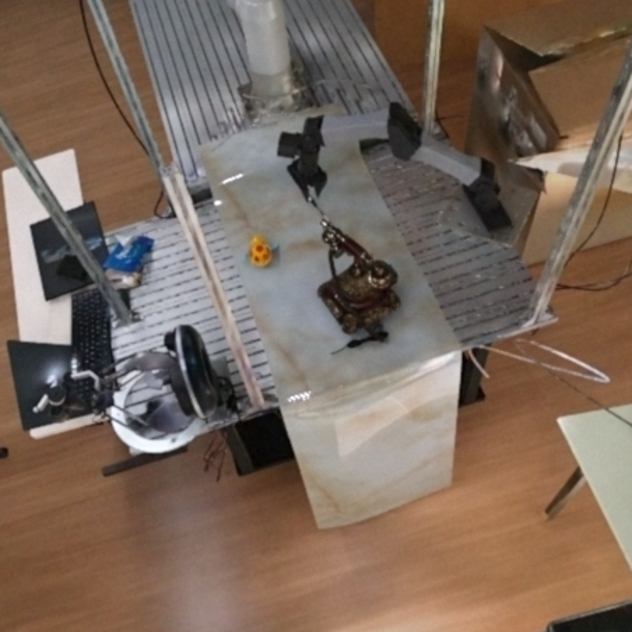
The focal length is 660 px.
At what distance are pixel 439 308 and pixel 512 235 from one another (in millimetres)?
317

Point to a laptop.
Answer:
(51, 283)

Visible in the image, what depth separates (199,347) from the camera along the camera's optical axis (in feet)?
5.33

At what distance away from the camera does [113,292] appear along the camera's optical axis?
1810mm

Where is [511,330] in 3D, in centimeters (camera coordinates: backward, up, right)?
(-183.6, -4.2, 51.9)

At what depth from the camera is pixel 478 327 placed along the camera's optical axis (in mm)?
1849

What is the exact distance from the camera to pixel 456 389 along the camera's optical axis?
1931 mm

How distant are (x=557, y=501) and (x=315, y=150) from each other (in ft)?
4.28

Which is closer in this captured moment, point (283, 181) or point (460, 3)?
point (283, 181)

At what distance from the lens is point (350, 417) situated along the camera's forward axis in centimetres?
183.5

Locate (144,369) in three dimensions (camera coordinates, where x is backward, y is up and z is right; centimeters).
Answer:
(-162.2, -13.5, -43.0)

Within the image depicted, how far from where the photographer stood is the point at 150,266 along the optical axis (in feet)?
6.77

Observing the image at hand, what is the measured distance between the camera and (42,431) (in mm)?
1804

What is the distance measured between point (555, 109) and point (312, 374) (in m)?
1.21

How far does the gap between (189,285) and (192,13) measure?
1.27 m

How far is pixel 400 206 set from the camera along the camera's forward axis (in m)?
2.10

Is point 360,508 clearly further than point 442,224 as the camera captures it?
Yes

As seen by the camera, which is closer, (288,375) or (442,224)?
(288,375)
